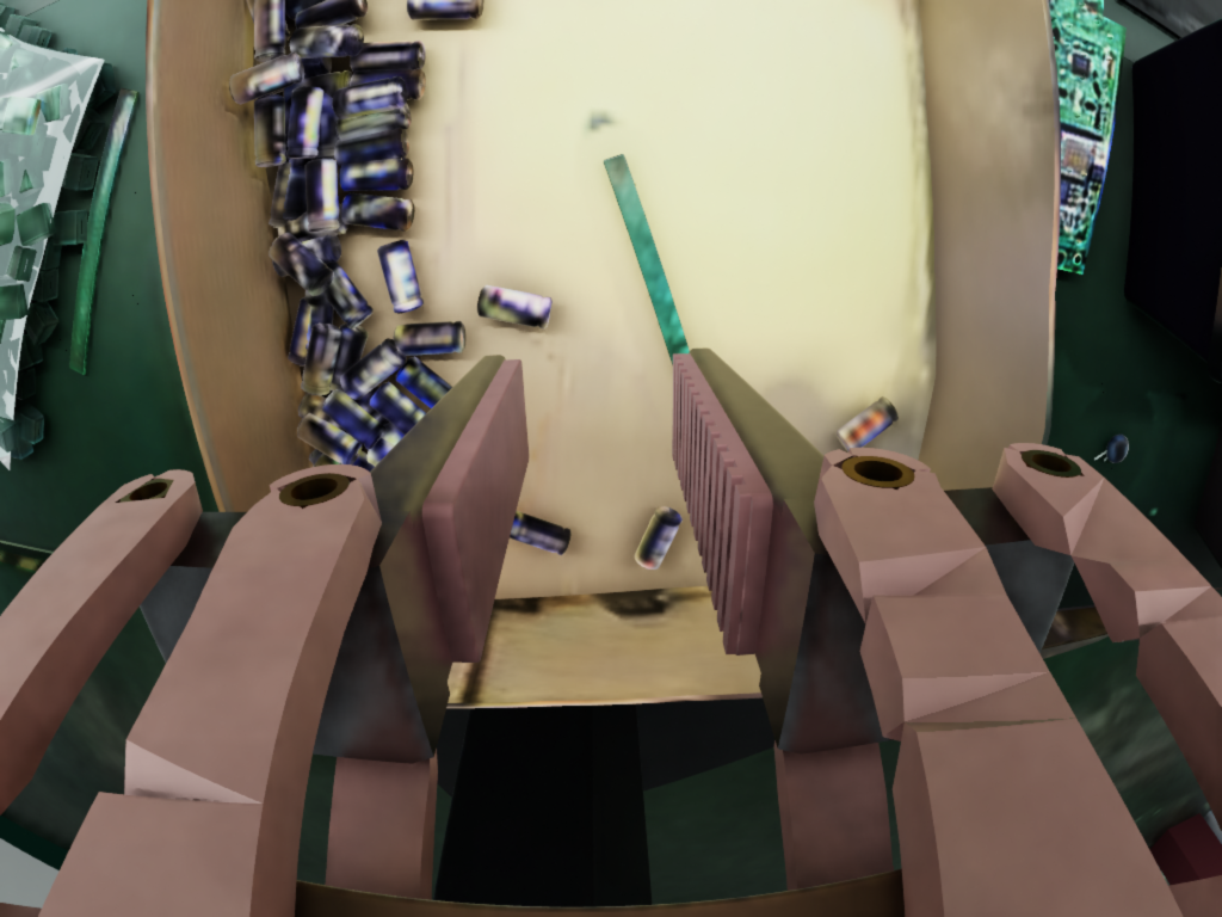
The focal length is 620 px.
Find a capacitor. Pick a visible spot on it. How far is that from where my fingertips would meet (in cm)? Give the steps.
Where the fingertips would meet: at (598, 410), depth ≈ 11.0 cm
Capacitor: at (512, 303), depth ≈ 15.0 cm
Forward = object depth − fingertip depth = 15.0 − 11.0 = 4.0 cm
Right of the fingertips ≈ -2.2 cm
Down from the fingertips ≈ -3.0 cm
Distance = √(forward² + right² + down²) = √(4.0² + (-2.2)² + (-3.0)²) = 5.5 cm
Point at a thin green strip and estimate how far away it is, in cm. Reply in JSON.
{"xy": [642, 253], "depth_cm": 15.1}
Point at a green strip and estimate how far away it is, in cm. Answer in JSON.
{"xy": [78, 342], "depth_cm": 15.5}
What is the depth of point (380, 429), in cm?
15.9
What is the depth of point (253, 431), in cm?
14.1
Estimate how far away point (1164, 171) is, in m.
0.126
